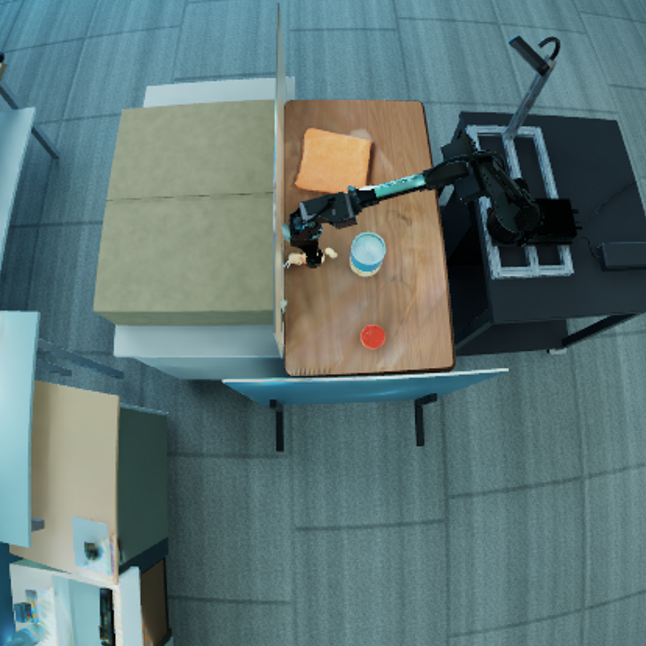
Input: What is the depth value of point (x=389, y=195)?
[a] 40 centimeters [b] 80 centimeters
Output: b
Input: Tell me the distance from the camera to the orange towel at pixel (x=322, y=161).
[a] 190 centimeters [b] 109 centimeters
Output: b
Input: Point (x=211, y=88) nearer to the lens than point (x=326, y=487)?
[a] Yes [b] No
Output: a
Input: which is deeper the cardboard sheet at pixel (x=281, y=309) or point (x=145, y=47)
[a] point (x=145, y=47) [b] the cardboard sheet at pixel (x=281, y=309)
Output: a
